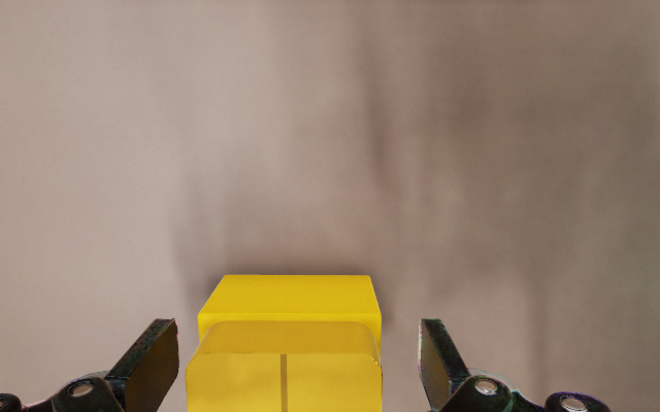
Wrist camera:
I need to point straight at the spot at (581, 181). How much left/right, how much up/down?
a. right by 0.112 metres, down by 0.055 metres b. left by 0.112 metres, up by 0.055 metres c. left by 0.112 metres, down by 0.055 metres d. right by 0.112 metres, up by 0.055 metres
d
I need to point straight at the spot at (474, 63). How much left/right, how much up/down?
a. left by 0.065 metres, down by 0.100 metres b. left by 0.065 metres, up by 0.100 metres c. right by 0.065 metres, up by 0.100 metres d. right by 0.065 metres, down by 0.100 metres
c
I need to point straight at the spot at (60, 52). How much left/right, how much up/down?
a. right by 0.093 metres, down by 0.104 metres b. left by 0.093 metres, down by 0.104 metres c. right by 0.093 metres, up by 0.104 metres d. left by 0.093 metres, up by 0.104 metres
d
would 0.03 metres of forward travel leave the gripper short of the spot at (474, 63)
a. No b. Yes
a
How much farther forward along the gripper's pointing direction is the spot at (581, 181) than the fingertips?
a. 0.019 metres b. 0.041 metres
a
Advance the TCP 0.04 metres along its approach direction: would it remain short of the spot at (60, 52)?
a. Yes b. No
b
